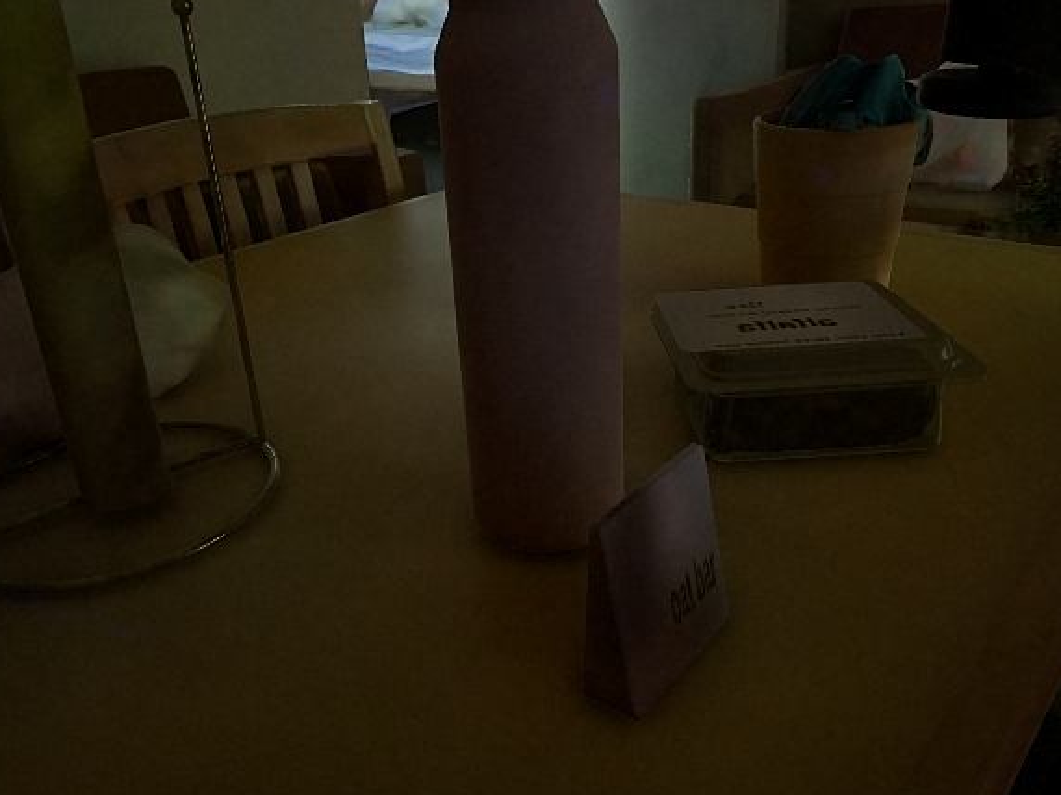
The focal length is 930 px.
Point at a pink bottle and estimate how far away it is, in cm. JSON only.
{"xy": [535, 238], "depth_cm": 34.8}
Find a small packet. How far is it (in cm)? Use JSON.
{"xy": [633, 606], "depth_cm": 31.0}
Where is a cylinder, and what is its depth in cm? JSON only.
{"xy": [47, 215], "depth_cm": 39.2}
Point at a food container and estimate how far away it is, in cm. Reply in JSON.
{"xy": [831, 434], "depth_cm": 46.4}
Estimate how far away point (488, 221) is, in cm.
35.0
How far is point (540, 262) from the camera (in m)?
0.35
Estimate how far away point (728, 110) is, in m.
2.27
